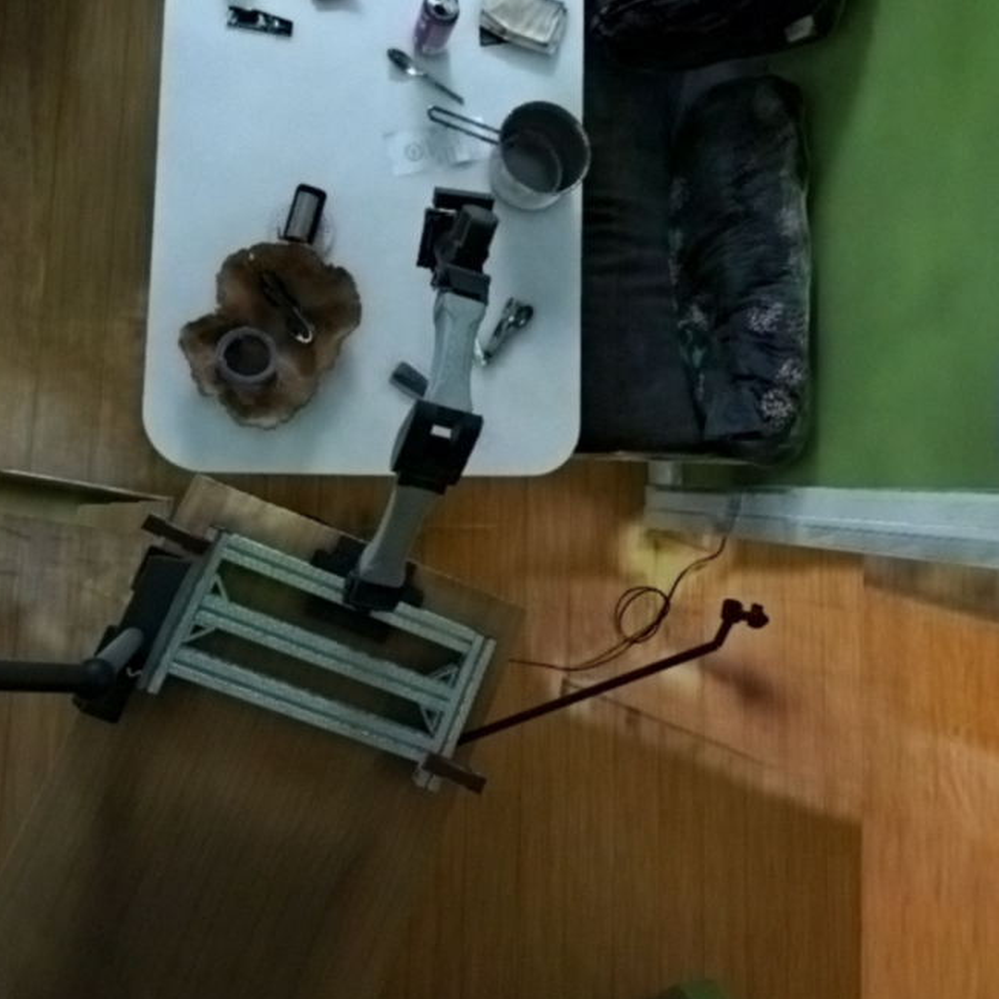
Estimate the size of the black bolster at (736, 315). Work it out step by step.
Physical span ≈ 83.8 cm
Opposite edges: (736, 78), (736, 459)
Apparent span = 459 - 78 = 381 px
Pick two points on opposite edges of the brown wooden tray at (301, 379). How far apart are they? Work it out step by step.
Physical span ≈ 29.4 cm
Opposite edges: (221, 404), (318, 254)
Apparent span = √((318 - 221)² + (404 - 254)²) = 179 px
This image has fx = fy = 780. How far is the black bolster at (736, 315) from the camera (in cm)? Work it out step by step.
Distance = focal length × physical span / apparent span = 780 × 83.8 / 381 = 171.6 cm
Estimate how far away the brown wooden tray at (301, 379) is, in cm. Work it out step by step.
Distance = focal length × physical span / apparent span = 780 × 29.4 / 179 = 128.1 cm
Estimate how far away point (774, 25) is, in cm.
158.6
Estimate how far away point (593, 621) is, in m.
2.21
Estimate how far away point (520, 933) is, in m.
2.08
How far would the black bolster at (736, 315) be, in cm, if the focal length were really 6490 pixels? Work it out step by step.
Distance = focal length × physical span / apparent span = 6490 × 83.8 / 381 = 1427.5 cm
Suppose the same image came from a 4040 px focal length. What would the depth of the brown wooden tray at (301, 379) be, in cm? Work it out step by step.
Distance = focal length × physical span / apparent span = 4040 × 29.4 / 179 = 663.6 cm
